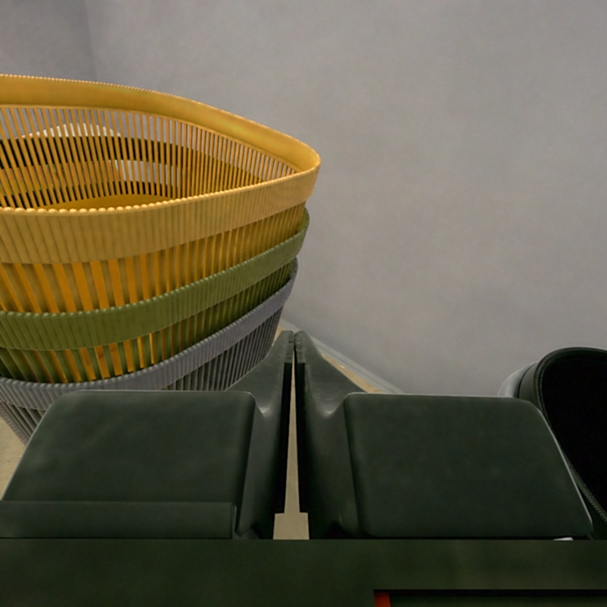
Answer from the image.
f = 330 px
The photo places the yellow basket seen at (125, 248) at a depth of 5.1 inches.
The distance from the yellow basket seen at (125, 248) to the green basket seen at (102, 332) is 1.7 inches.
Between the green basket seen at (102, 332) and the spot at pixel (551, 29), the one that lies farther from the camera is the spot at pixel (551, 29).
In this image, the depth of the spot at pixel (114, 81) is roughly 27.3 inches.
